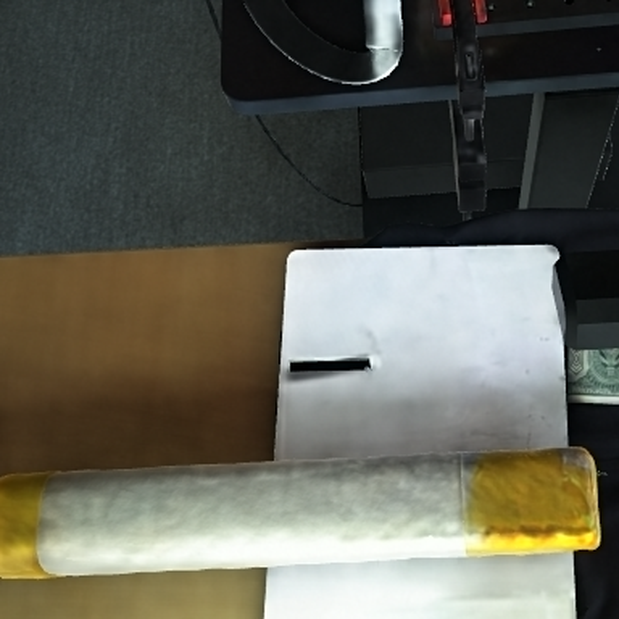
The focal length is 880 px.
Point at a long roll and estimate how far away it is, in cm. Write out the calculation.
Position in the image: (202, 519)
Endpoints: (299, 459), (305, 563)
Size in the image = √((305 − 299)² + (563 − 459)²) = 104 px
Actual size ≈ 6.3 cm
Distance from the camera = focal length × actual size ÷ size in the image = 880 × 6.3 ÷ 104 = 53.3 cm
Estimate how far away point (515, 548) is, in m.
0.523
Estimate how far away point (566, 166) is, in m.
1.045
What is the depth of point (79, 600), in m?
0.596
